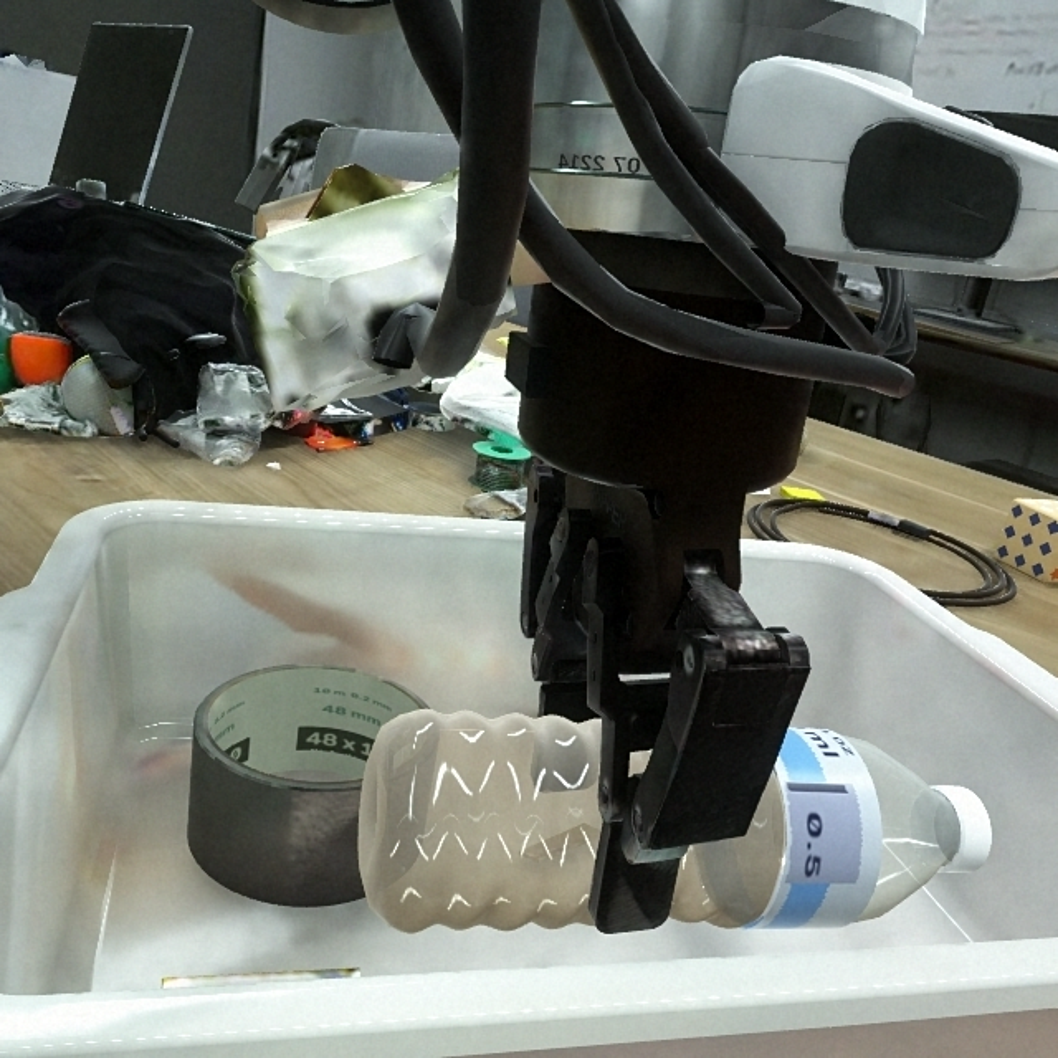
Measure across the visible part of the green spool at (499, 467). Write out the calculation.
Actual size ~ 3.9 cm
Opposite edges: (476, 464), (523, 471)
Size in pixels = sqrt((523 - 476)**2 + (471 - 464)**2) = 48 px
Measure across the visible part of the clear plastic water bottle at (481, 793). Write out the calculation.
Actual size ~ 5.6 cm
Opposite edges: (481, 714), (481, 925)
Size in pixels = 925 - 714 = 211 px
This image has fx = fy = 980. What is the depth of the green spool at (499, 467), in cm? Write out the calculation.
Distance from the camera = focal length * actual size / size in pixels = 980 * 3.9 / 48 = 79.6 cm
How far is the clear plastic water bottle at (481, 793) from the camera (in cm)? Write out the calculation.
Distance from the camera = focal length * actual size / size in pixels = 980 * 5.6 / 211 = 26.0 cm
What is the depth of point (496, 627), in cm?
43.5
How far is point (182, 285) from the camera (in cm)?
81.8
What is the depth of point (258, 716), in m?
0.374
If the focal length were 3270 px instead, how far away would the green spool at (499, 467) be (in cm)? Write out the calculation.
Distance from the camera = focal length * actual size / size in pixels = 3270 * 3.9 / 48 = 265.7 cm
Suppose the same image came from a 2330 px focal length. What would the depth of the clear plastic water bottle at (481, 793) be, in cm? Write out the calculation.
Distance from the camera = focal length * actual size / size in pixels = 2330 * 5.6 / 211 = 61.8 cm
